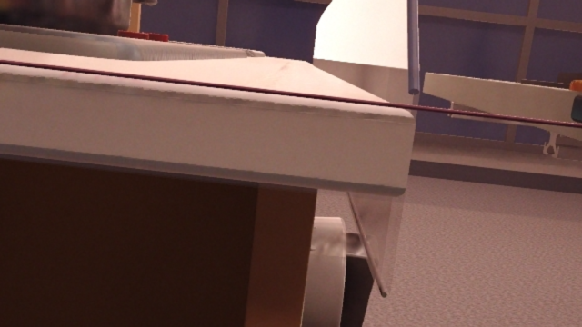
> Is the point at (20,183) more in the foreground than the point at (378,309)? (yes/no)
Yes
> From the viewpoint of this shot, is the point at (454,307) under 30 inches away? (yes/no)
No
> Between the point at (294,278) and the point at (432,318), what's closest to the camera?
The point at (294,278)
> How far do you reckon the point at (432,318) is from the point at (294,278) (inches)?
About 62.7 inches
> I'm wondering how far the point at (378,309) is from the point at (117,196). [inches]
About 61.2 inches
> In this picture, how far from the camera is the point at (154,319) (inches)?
About 4.4 inches
